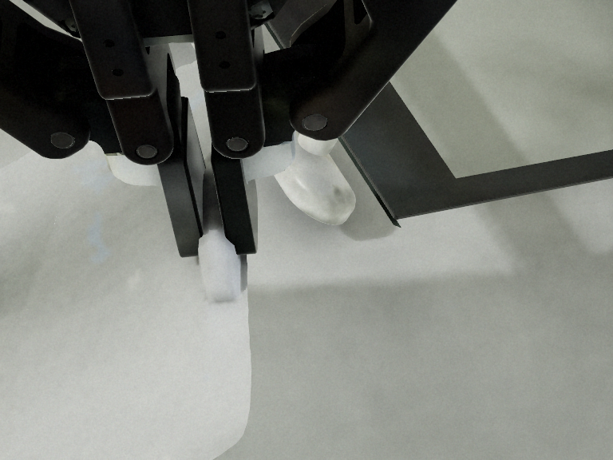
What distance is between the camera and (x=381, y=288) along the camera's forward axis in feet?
2.291

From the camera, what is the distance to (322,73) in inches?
19.06

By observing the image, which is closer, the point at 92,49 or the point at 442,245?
the point at 92,49

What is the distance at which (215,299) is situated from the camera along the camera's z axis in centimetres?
51.2

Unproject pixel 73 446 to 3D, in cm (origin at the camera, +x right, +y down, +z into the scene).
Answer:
(-5.6, 5.2, 51.5)

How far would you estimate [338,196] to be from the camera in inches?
27.41

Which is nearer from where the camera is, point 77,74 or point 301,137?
point 77,74

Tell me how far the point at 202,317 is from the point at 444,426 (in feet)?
0.552

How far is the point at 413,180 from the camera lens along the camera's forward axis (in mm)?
658

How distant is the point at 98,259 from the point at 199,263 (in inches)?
1.92

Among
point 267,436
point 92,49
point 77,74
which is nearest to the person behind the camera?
point 92,49

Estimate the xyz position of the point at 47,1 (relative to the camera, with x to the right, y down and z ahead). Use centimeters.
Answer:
(-5.4, -4.8, 45.2)

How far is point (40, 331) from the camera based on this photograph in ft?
1.794

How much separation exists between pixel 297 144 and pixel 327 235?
0.033 metres

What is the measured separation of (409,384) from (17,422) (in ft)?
0.573

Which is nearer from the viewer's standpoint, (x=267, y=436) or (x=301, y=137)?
(x=267, y=436)

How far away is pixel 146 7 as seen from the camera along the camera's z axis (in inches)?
17.81

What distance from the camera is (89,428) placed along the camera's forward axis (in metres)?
0.516

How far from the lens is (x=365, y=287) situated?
698mm

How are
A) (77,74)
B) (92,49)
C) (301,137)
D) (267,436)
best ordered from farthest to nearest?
(301,137) > (267,436) > (77,74) > (92,49)

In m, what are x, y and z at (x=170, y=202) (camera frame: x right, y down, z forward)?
(-0.032, -0.006, 0.502)

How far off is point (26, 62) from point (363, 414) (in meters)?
0.213

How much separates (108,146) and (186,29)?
46 mm
